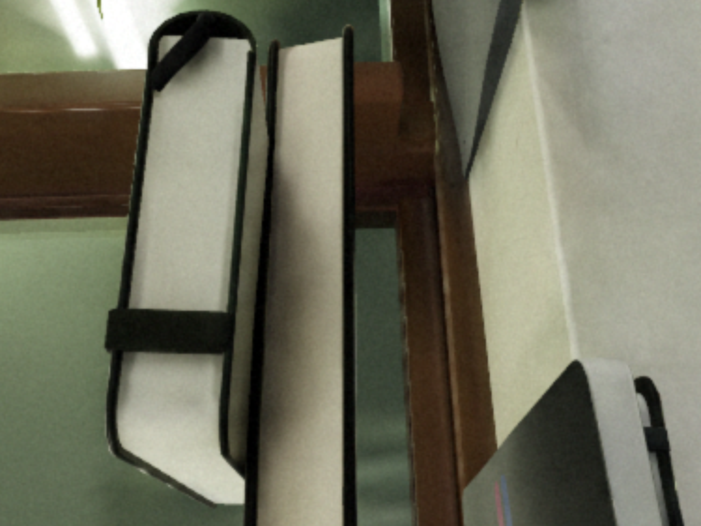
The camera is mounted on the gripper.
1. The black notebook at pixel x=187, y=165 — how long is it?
Best guess, 7.7 cm.
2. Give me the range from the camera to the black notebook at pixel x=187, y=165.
About 10.8 cm from the camera.
